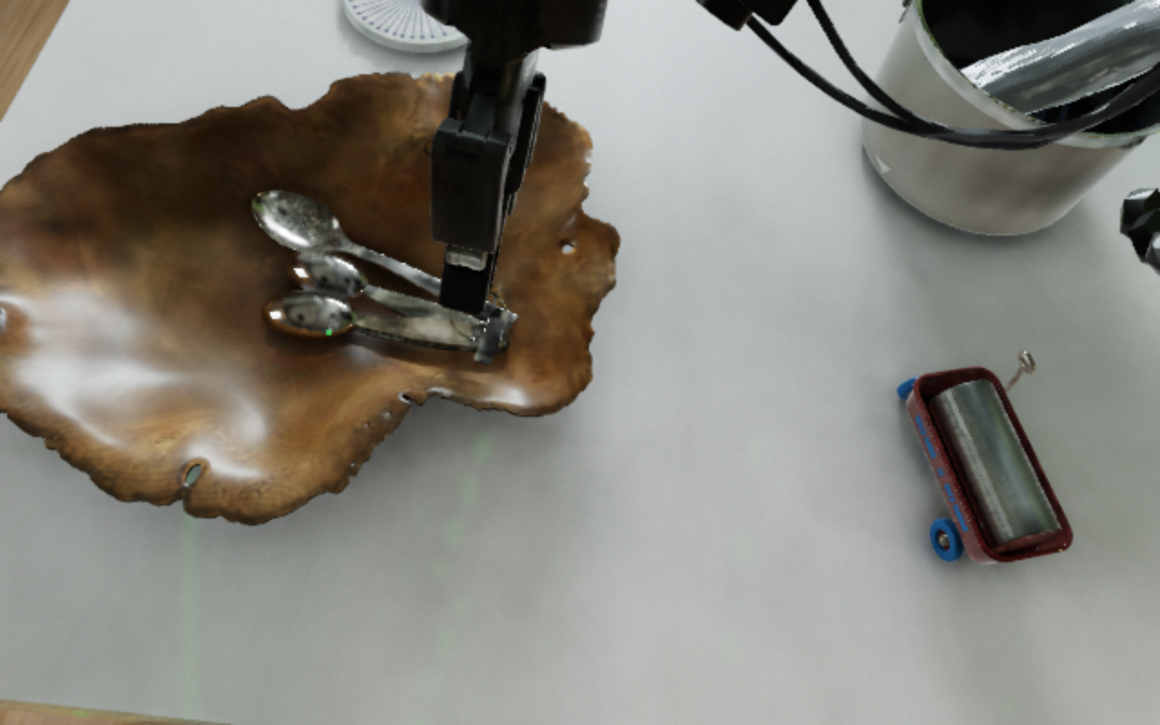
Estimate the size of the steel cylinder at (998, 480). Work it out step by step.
True span ≈ 8.3 cm
Edge pixels: (953, 386), (1029, 545)
Span in the image = √((1029 − 953)² + (545 − 386)²) = 176 px
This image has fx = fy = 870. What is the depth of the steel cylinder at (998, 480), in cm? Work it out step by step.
Distance = focal length × true span / span in the image = 870 × 8.3 / 176 = 41.0 cm
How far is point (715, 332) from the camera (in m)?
0.502
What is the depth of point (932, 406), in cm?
45.3
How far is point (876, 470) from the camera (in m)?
0.473
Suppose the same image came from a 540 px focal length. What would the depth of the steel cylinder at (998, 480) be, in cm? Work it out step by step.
Distance = focal length × true span / span in the image = 540 × 8.3 / 176 = 25.5 cm
